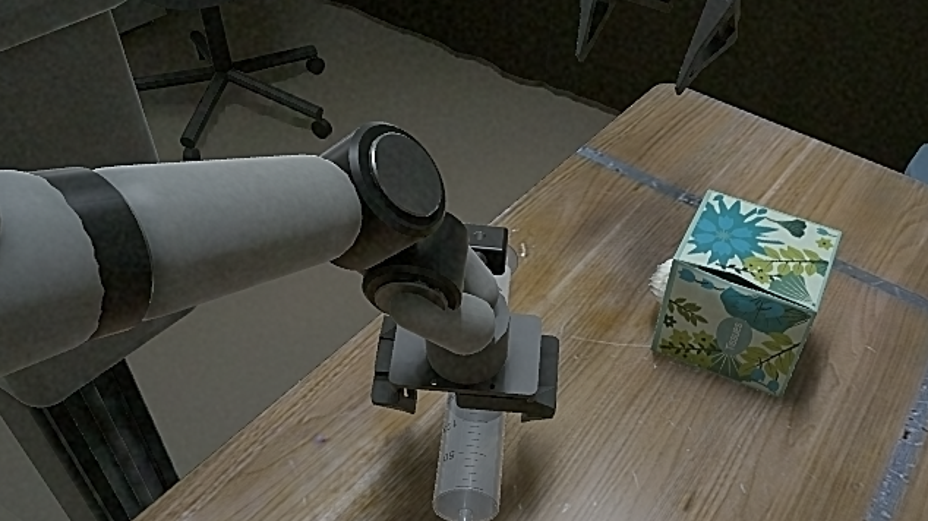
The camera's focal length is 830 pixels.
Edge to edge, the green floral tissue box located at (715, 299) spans 12.4 cm.
